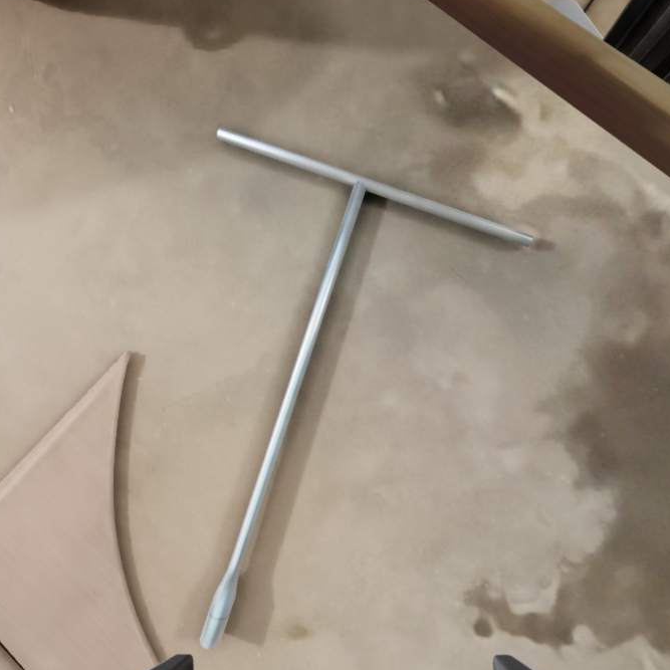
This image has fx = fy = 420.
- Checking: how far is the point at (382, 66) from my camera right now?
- Roughly 24.1 cm.
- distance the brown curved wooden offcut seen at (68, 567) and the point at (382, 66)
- Roughly 37.4 cm.
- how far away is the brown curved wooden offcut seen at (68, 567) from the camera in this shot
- Roughly 28.8 cm.
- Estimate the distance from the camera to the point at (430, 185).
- Roughly 23.8 cm.
